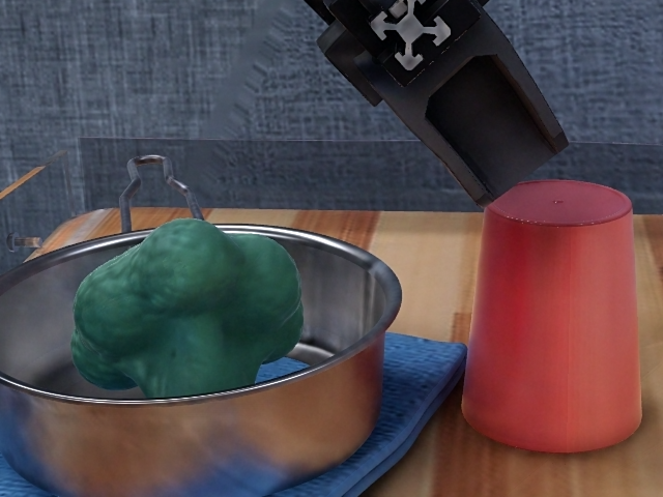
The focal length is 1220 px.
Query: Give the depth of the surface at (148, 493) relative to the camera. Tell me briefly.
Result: It's about 234 mm away.
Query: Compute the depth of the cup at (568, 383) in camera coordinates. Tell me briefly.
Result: Estimated at 269 mm.
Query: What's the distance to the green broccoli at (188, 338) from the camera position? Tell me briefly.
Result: About 246 mm from the camera.
